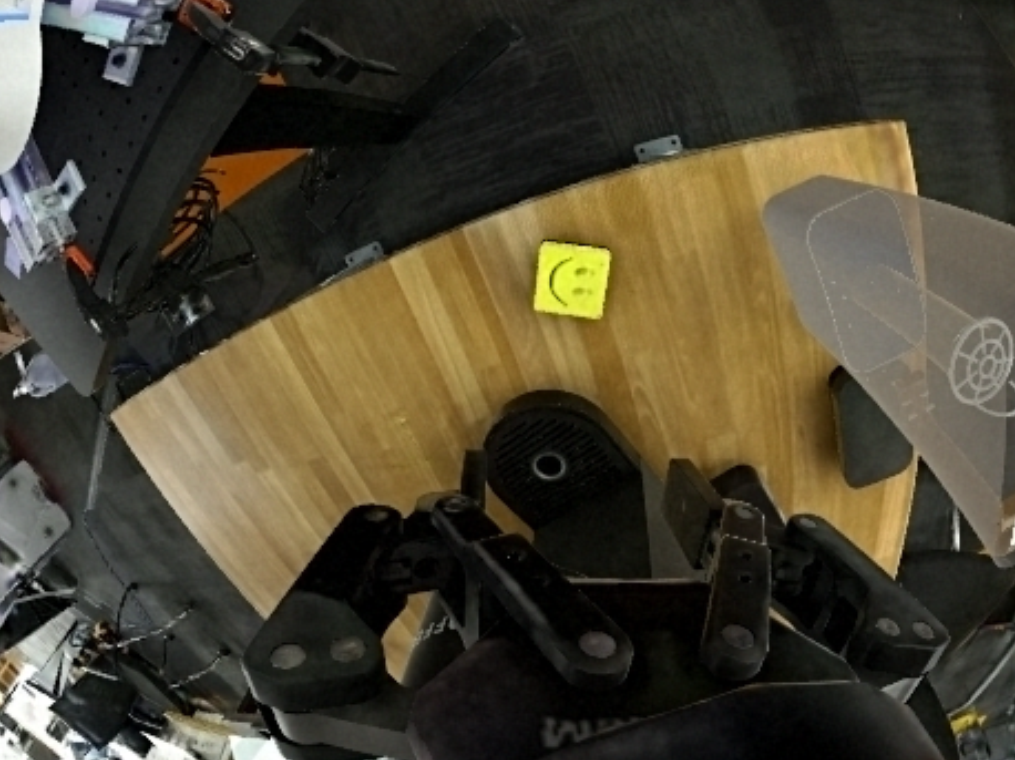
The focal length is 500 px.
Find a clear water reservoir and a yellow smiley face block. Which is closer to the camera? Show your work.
Clear water reservoir: at (927, 302), depth ≈ 12.8 cm
Yellow smiley face block: at (568, 273), depth ≈ 33.6 cm
Comparison: 12.8 < 33.6
Answer: clear water reservoir
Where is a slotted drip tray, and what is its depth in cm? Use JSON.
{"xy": [623, 466], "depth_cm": 40.7}
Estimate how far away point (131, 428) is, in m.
0.546
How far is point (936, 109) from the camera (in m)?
0.607
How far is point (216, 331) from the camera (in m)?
1.306
